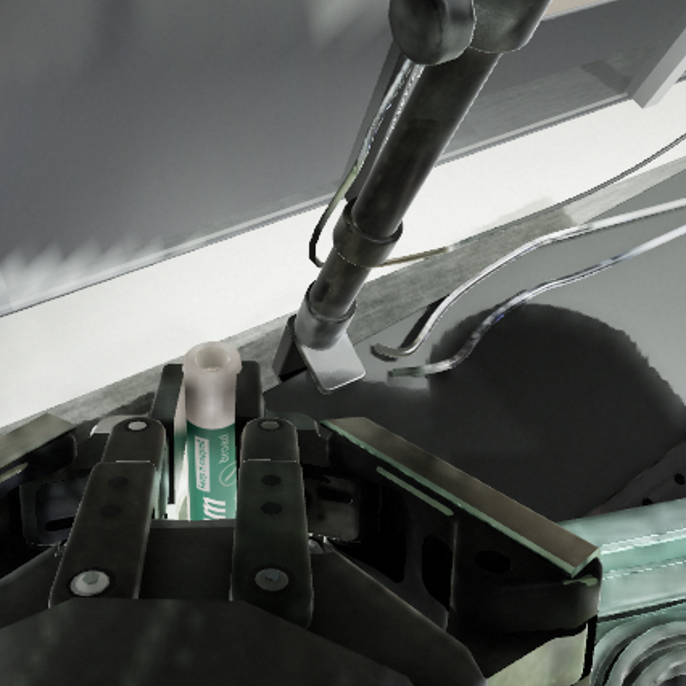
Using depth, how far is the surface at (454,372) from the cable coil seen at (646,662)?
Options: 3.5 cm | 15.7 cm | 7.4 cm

15.7 cm

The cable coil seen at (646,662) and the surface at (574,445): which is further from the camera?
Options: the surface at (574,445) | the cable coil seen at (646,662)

the surface at (574,445)

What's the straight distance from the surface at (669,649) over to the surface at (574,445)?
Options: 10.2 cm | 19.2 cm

10.2 cm

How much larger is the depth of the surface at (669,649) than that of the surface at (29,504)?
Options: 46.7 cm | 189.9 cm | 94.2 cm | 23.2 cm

23.2 cm

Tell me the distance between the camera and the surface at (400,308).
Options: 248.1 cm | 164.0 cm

164.0 cm

